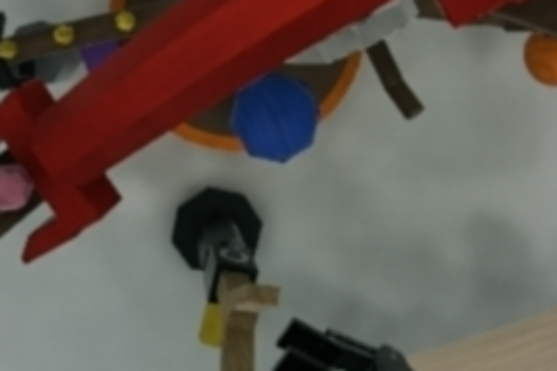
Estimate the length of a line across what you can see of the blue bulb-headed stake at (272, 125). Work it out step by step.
Actual size ≈ 3.2 cm
Edges: (264, 159), (285, 77)
Size in the image = √((285 − 264)² + (159 − 77)²) = 85 px
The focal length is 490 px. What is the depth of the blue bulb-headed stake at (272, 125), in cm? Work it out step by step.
Distance from the camera = focal length × actual size / size in the image = 490 × 3.2 / 85 = 18.4 cm
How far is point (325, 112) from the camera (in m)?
0.248
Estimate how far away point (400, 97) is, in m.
0.103
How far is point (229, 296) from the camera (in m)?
0.190
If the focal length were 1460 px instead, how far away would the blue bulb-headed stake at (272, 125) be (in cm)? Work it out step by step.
Distance from the camera = focal length × actual size / size in the image = 1460 × 3.2 / 85 = 55.0 cm
